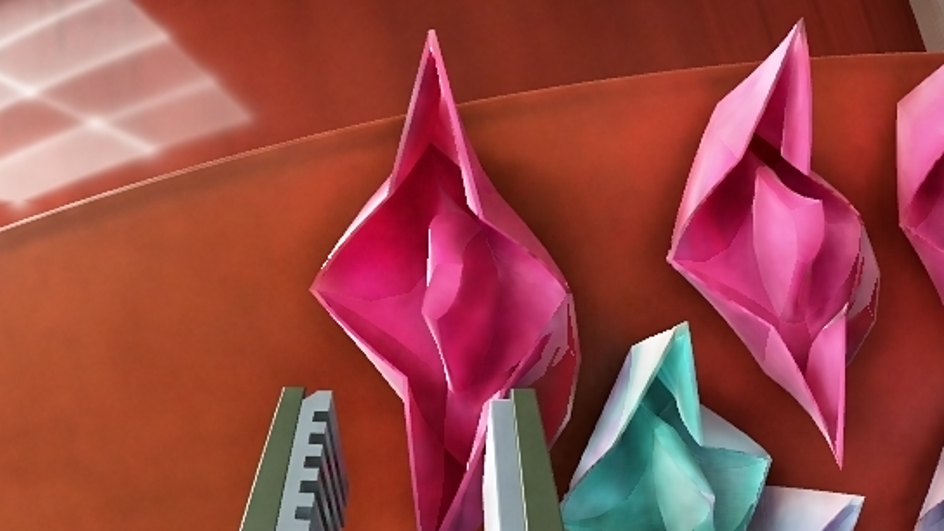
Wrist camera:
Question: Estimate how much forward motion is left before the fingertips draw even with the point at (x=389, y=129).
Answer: approx. 4.9 centimeters

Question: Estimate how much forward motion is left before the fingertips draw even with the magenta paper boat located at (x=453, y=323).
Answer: approx. 1.1 centimeters

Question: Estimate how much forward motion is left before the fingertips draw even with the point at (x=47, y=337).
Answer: approx. 2.2 centimeters

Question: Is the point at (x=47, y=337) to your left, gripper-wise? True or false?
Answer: true

